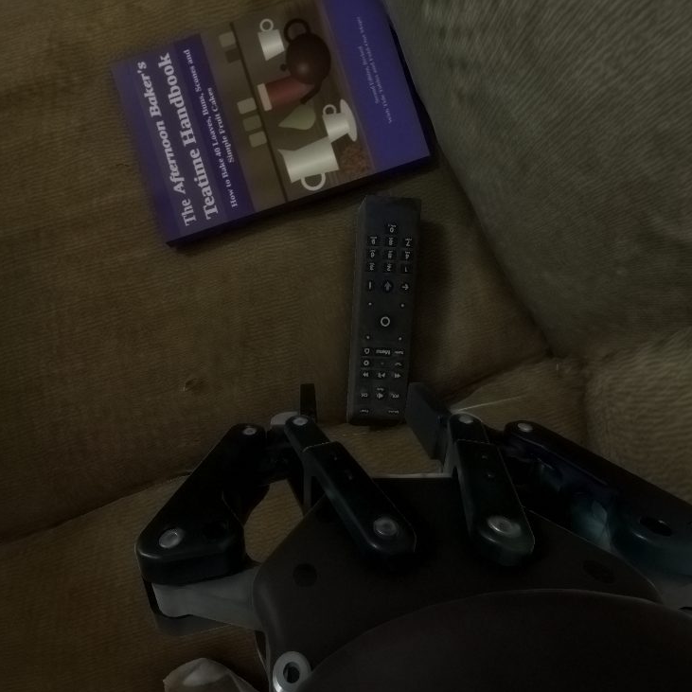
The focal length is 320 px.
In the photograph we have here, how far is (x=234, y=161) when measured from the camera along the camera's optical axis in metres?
0.267

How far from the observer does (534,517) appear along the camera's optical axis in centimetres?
8.5

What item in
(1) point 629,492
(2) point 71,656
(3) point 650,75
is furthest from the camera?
(2) point 71,656

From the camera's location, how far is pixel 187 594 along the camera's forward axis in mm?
61

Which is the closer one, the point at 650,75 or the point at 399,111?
the point at 650,75

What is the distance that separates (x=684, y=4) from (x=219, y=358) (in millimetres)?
292

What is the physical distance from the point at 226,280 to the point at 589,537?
26.8 centimetres

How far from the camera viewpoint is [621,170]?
189mm

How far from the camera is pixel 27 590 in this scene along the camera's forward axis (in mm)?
220

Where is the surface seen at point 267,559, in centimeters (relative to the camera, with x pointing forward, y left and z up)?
(6.4, 1.9, -4.8)

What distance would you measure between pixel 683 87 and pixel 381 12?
0.791ft

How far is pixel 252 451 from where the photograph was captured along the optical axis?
10.0 centimetres

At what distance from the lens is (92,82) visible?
0.880 ft

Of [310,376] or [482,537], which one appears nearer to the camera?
[482,537]

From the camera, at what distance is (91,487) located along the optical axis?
0.818ft

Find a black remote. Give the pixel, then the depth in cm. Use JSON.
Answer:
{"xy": [388, 359], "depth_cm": 26.2}

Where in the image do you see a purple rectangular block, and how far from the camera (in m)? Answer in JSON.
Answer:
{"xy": [240, 107], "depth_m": 0.273}

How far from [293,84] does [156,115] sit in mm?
116

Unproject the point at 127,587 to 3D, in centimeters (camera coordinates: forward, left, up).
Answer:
(22.4, 19.3, -20.9)
